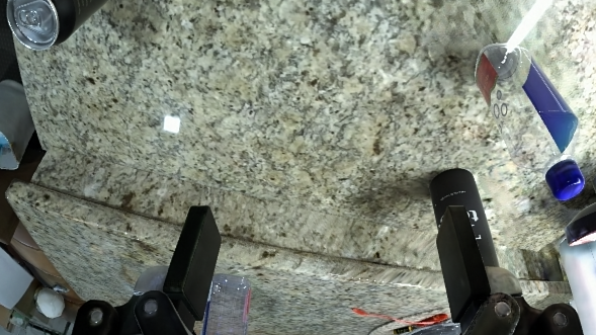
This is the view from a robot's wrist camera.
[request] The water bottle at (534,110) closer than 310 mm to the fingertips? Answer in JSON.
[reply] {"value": true}
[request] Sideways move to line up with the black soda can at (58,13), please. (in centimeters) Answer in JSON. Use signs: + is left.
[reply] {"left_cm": 18.9}
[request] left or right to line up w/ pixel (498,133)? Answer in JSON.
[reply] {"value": "right"}
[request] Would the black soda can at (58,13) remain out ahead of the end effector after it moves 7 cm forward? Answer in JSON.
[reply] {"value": true}
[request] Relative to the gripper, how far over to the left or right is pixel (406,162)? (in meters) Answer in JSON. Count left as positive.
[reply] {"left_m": -0.105}
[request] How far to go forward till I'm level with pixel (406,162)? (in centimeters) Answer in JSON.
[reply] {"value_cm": 26.9}
